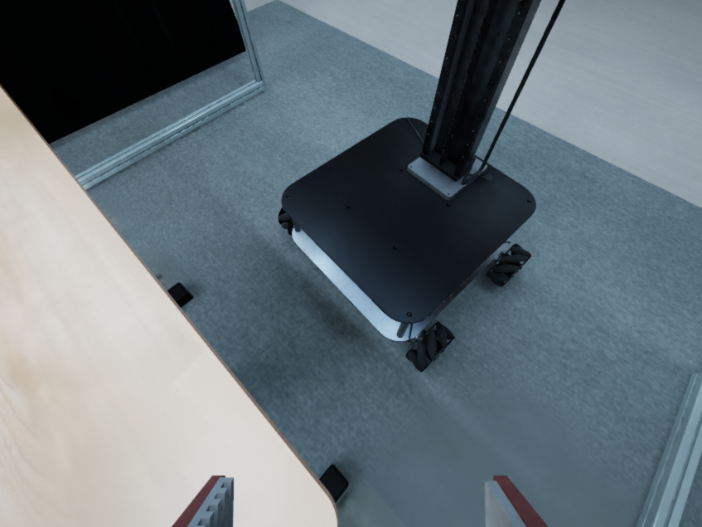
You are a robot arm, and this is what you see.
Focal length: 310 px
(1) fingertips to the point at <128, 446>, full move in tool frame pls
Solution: 16.9 cm to the left / 6.2 cm down / 14.2 cm forward
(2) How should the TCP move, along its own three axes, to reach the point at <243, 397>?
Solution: 9.1 cm to the left / 3.3 cm down / 15.7 cm forward
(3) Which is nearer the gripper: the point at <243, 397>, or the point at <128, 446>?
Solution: the point at <243, 397>
